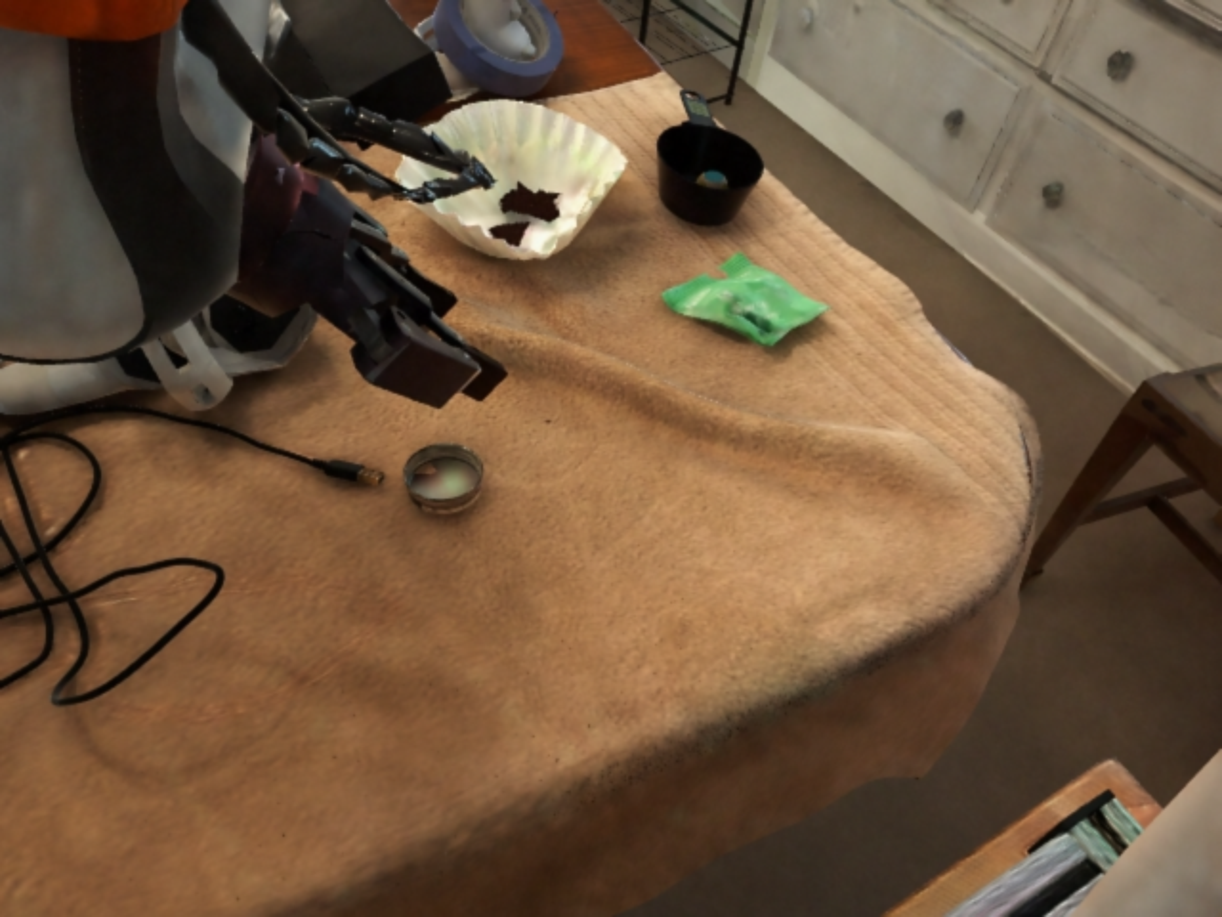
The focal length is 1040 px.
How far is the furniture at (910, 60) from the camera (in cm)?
219.6
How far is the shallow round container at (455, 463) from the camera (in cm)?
58.5
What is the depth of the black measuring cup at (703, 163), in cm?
81.9
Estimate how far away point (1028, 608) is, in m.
1.575
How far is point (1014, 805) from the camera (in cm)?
136.3
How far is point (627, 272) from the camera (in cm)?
74.2
